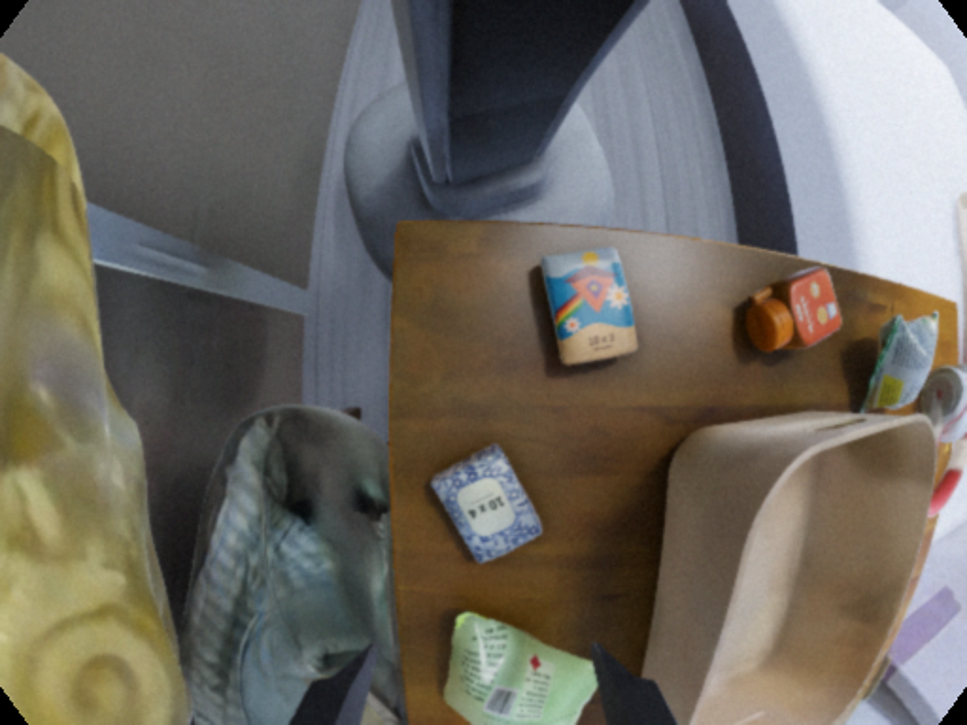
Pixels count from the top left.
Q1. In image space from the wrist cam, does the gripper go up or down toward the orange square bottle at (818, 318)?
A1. Up.

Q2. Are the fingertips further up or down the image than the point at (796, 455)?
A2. Down.

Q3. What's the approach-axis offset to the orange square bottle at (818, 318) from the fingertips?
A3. 96 mm.

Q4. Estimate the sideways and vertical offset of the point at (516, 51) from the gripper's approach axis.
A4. Right 29 mm, up 375 mm.

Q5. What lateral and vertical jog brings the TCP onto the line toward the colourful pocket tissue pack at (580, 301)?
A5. Right 58 mm, up 142 mm.

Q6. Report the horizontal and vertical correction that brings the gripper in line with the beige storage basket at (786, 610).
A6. Right 302 mm, down 141 mm.

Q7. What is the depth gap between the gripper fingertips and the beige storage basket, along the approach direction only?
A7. 138 mm.

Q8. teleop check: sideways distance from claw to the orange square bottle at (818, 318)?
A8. Right 247 mm.

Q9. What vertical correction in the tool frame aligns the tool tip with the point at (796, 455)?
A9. Up 63 mm.

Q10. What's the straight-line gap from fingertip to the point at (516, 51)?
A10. 404 mm.

